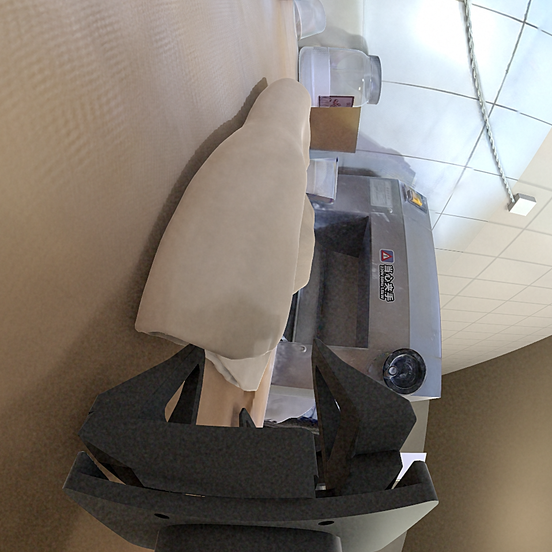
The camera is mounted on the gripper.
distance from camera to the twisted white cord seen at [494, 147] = 667mm
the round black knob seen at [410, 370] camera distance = 564mm
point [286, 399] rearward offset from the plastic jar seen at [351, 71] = 675mm
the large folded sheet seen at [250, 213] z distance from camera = 143mm
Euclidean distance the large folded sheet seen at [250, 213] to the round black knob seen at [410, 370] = 558mm
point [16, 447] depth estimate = 60mm
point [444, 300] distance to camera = 1732mm
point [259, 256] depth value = 140mm
